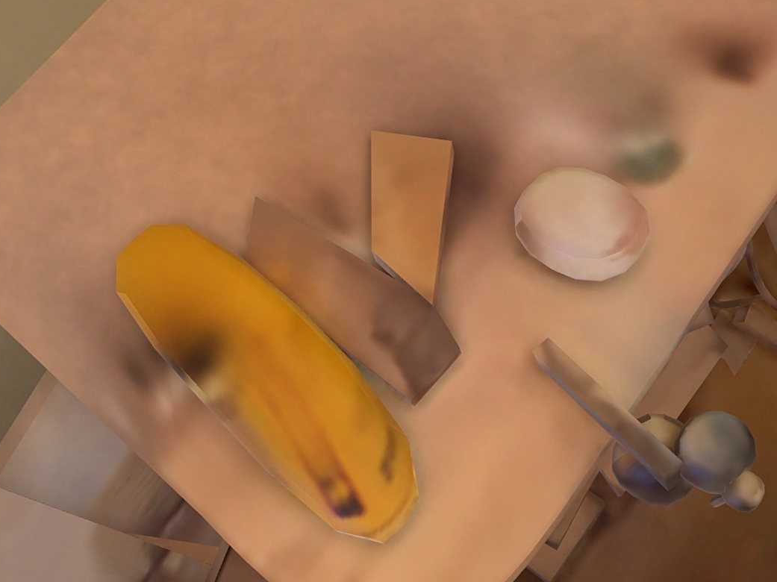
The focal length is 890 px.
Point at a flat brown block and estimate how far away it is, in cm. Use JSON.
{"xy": [389, 330], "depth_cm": 59.3}
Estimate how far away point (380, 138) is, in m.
0.686
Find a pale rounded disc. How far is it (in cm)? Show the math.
Position in the image: (587, 207)
Opposite edges: (521, 194), (641, 253)
Size in the image = sqrt((641 - 521)^2 + (253 - 194)^2) = 134 px
True size: about 8.4 cm
Distance from the camera = focal length * true size / size in the image = 890 * 8.4 / 134 = 55.8 cm
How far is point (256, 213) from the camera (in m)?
0.673
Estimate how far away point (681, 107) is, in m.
0.642
